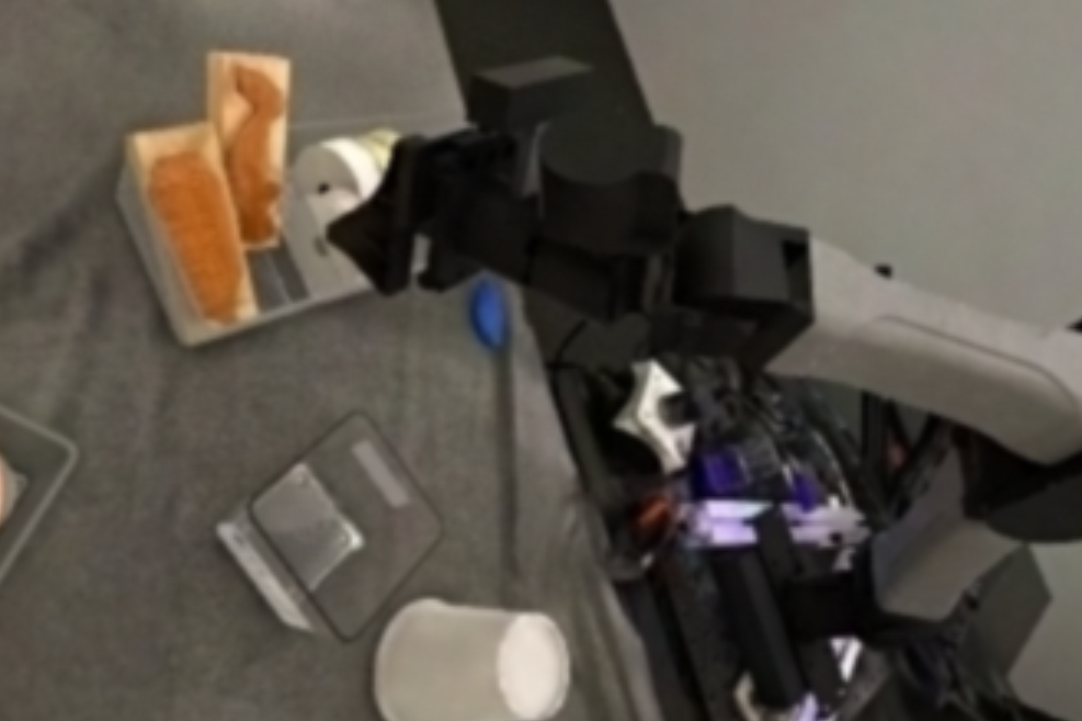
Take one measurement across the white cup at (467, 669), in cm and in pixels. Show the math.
Physical size ~ 13.2 cm
Opposite edges: (374, 669), (568, 669)
Size in pixels = 568 - 374 = 194 px
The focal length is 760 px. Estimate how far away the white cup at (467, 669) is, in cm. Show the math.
Depth = focal length * physical size / size in pixels = 760 * 13.2 / 194 = 51.7 cm
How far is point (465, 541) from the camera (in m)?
0.601
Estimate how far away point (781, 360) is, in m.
0.415
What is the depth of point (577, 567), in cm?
66.7
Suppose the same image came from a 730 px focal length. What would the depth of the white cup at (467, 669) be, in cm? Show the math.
Depth = focal length * physical size / size in pixels = 730 * 13.2 / 194 = 49.7 cm
